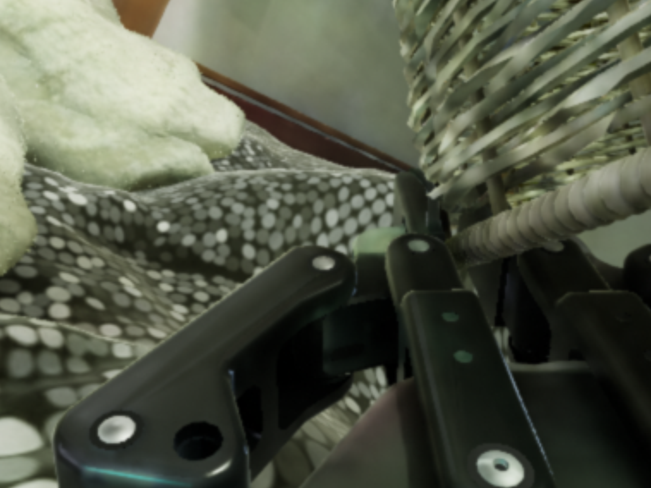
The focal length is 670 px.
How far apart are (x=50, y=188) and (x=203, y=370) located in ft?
1.432

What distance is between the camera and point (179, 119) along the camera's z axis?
600 millimetres

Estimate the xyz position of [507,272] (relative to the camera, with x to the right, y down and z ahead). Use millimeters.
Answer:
(37, 5, 138)

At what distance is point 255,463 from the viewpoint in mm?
111

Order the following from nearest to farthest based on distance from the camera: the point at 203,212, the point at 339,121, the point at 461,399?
the point at 461,399, the point at 203,212, the point at 339,121

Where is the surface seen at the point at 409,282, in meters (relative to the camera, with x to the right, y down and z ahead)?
(0.014, 0.006, 0.115)

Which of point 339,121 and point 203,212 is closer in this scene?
point 203,212

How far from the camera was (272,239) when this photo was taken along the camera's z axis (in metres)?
0.557

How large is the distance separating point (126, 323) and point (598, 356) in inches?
13.11

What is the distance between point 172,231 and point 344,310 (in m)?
0.426

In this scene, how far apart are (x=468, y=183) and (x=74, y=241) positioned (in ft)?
1.221

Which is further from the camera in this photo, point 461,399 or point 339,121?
point 339,121

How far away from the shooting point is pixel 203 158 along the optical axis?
24.60 inches

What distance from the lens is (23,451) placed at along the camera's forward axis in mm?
242

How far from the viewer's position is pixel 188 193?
0.569 metres

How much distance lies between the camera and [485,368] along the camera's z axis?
0.088 meters

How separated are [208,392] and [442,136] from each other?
0.078 metres

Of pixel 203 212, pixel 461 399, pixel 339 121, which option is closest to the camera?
pixel 461 399

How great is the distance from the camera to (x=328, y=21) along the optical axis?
1.269 metres

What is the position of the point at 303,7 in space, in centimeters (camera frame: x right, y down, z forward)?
(-4.2, -44.9, 122.7)

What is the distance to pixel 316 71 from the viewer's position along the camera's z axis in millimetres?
1301

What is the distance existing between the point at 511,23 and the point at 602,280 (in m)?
0.047

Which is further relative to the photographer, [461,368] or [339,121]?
[339,121]
